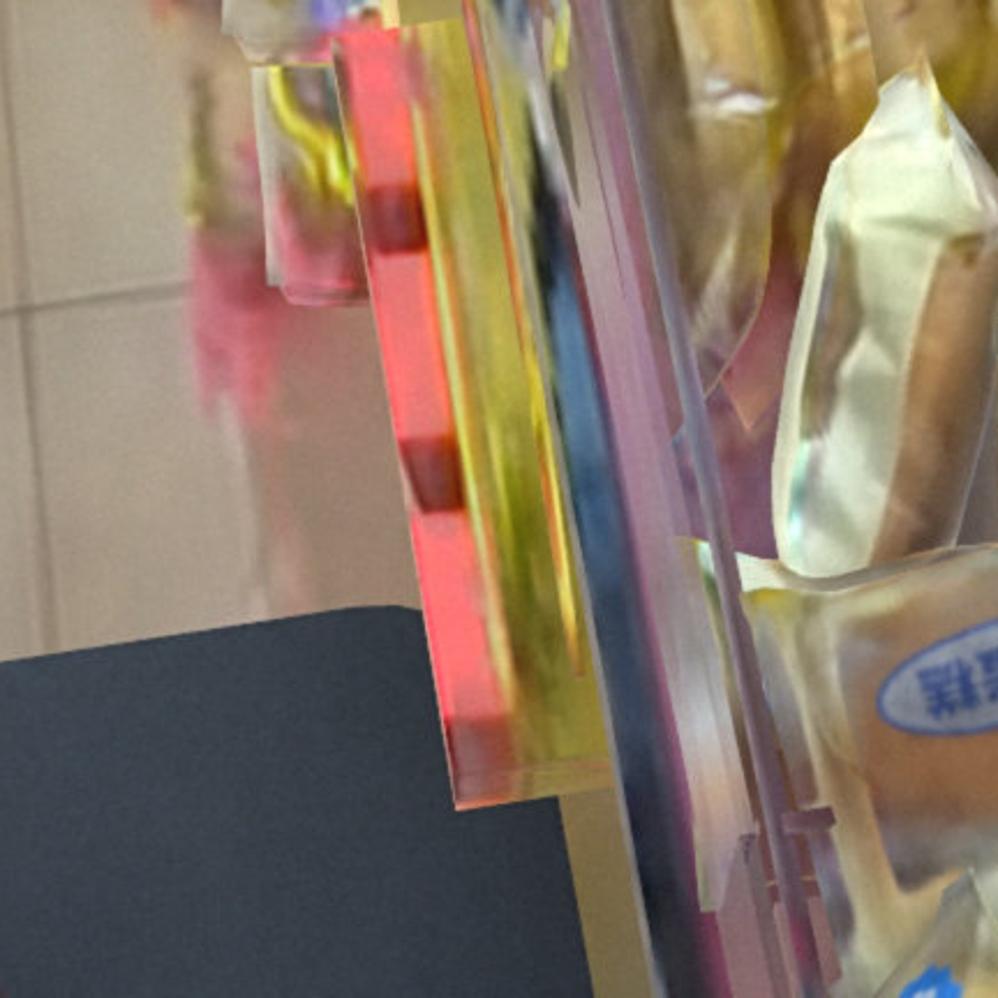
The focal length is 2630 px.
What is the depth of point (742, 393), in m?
0.71
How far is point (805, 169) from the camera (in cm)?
65.9
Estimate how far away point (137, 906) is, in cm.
112.5
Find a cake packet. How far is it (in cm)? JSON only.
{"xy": [899, 437], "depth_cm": 64.3}
